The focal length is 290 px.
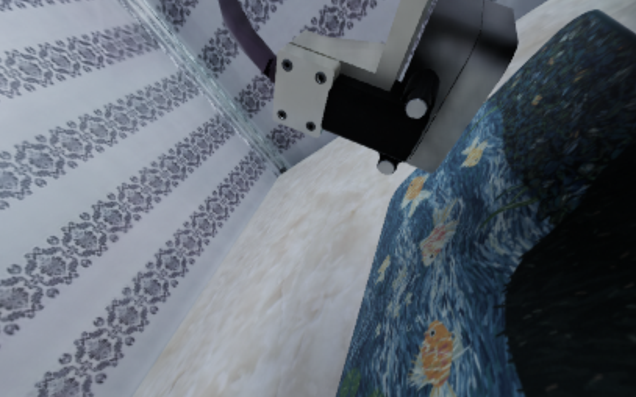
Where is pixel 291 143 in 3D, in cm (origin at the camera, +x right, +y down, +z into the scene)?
(-8.0, -15.4, 88.8)

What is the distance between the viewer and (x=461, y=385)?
0.221 ft

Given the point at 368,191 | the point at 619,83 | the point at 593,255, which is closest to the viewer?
the point at 593,255

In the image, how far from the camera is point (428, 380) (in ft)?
0.253

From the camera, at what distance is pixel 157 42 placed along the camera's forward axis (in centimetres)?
75.9

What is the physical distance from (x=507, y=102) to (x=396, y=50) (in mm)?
97

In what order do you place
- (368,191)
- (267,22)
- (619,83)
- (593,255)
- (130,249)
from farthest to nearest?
1. (267,22)
2. (130,249)
3. (368,191)
4. (619,83)
5. (593,255)

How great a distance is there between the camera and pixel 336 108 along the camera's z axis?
0.076 meters

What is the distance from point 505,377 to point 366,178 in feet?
1.273

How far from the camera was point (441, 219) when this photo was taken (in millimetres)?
126

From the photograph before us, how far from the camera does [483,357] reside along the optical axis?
0.220ft

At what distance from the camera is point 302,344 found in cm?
25.2

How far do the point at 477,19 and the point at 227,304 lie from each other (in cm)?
43.4

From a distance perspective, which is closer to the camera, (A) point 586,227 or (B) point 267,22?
(A) point 586,227

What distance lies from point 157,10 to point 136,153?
407 millimetres

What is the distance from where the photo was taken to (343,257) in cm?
32.0

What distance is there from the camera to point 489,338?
6.9cm

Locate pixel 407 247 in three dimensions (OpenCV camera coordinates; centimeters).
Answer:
(4.3, 2.5, 13.9)

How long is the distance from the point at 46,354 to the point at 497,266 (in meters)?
0.553

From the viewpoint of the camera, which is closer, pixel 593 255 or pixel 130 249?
pixel 593 255

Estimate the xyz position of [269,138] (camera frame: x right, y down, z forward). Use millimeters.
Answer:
(-147, -170, 897)

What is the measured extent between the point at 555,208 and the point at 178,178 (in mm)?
689

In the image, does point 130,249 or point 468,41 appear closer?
point 468,41
